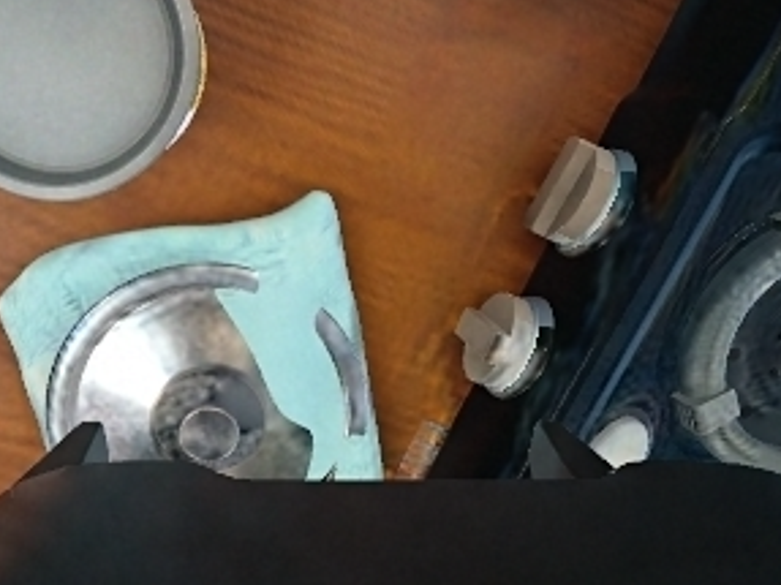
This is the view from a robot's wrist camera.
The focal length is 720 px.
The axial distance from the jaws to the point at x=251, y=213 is 4 inches.
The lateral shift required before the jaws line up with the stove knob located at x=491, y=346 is 2 inches to the right.
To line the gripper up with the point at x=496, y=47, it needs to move 2 inches to the right.
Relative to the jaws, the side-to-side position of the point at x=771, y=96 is 5 inches to the right.
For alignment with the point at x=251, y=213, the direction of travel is left.
